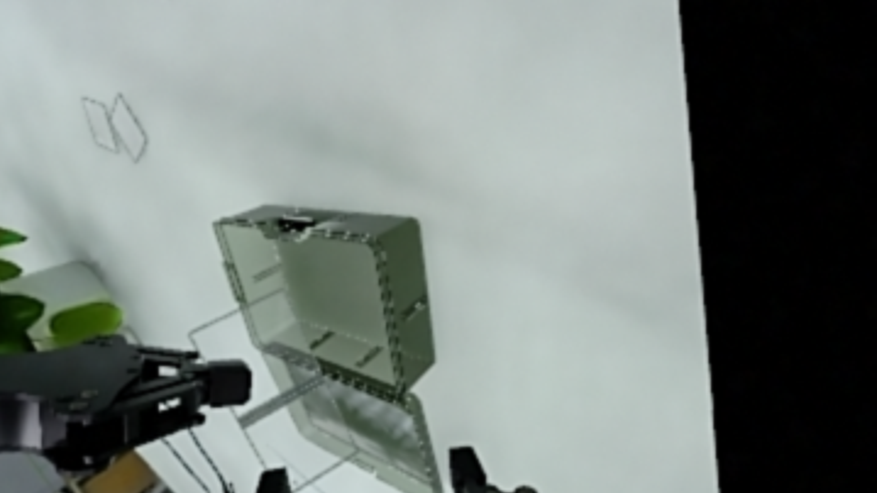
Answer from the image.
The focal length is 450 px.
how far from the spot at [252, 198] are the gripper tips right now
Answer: 269 millimeters
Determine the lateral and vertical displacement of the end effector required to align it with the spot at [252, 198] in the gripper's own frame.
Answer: Left: 81 millimeters, then up: 72 millimeters
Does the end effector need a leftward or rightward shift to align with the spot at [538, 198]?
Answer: Right
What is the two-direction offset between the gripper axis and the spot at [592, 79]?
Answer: Right: 96 millimeters, then up: 140 millimeters
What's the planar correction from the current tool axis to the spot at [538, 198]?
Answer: Right: 88 millimeters, then up: 90 millimeters
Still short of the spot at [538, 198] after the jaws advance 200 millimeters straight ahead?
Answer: No
